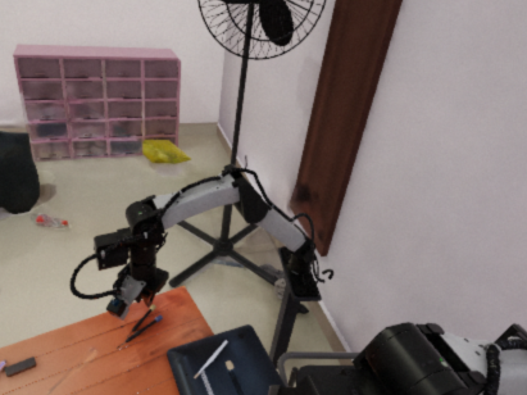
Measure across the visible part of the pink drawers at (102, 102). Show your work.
True size ≈ 88.0 cm
Edges: (21, 102), (179, 102)
Size in the image = 179 − 21 = 158 px
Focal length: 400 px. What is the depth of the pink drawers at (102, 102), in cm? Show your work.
Distance from the camera = focal length × true size ÷ size in the image = 400 × 88.0 ÷ 158 = 222.8 cm
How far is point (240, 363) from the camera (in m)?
0.90
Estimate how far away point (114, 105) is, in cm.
238.6
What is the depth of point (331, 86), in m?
1.37
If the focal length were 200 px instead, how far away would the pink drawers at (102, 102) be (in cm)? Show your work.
Distance from the camera = focal length × true size ÷ size in the image = 200 × 88.0 ÷ 158 = 111.4 cm
